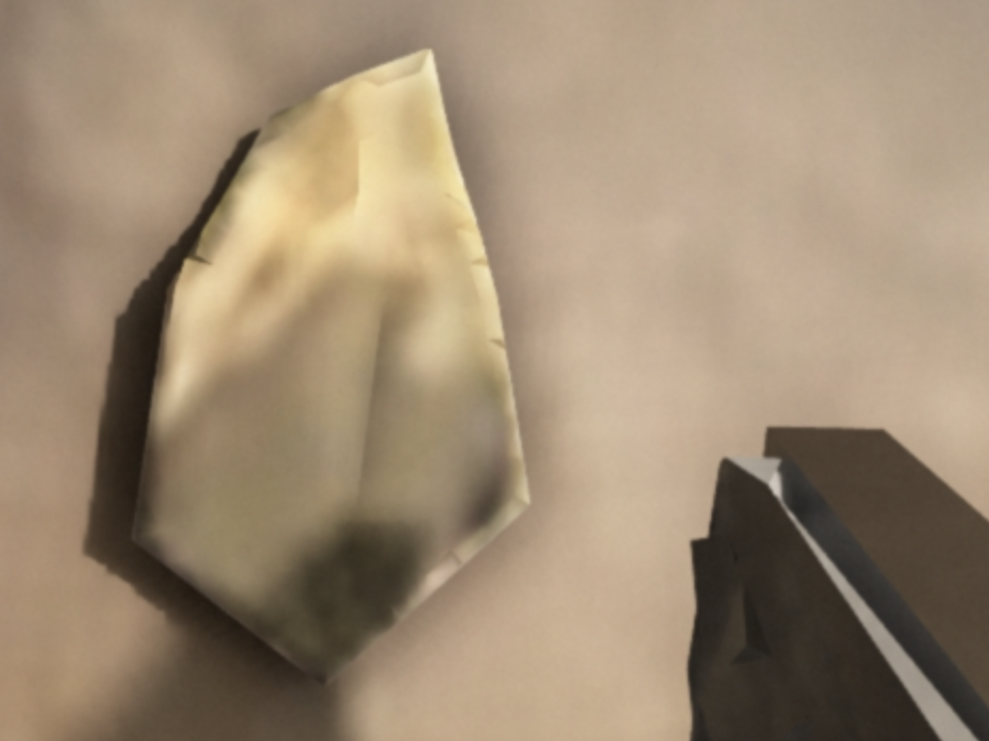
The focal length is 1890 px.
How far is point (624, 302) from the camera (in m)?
0.12
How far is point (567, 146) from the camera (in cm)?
11.6
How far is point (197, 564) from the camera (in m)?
0.10
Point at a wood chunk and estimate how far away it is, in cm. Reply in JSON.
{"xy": [366, 434], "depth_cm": 10.4}
